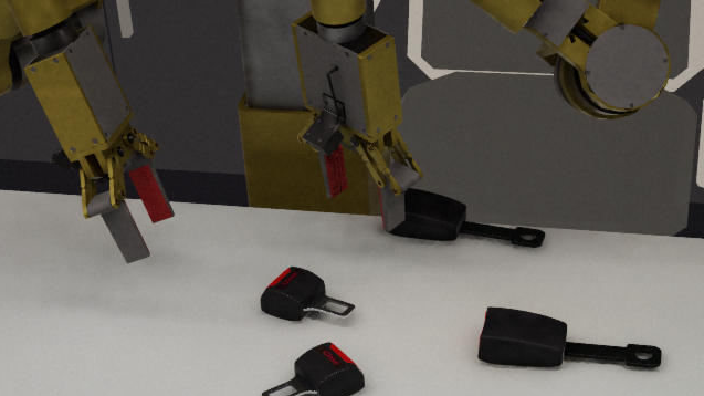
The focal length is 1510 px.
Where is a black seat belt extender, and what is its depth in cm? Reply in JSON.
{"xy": [283, 301], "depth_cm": 141.1}
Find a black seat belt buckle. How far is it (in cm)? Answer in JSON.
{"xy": [431, 219], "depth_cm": 149.7}
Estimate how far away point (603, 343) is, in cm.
135.4
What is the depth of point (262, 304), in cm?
142.8
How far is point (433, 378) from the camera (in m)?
1.33
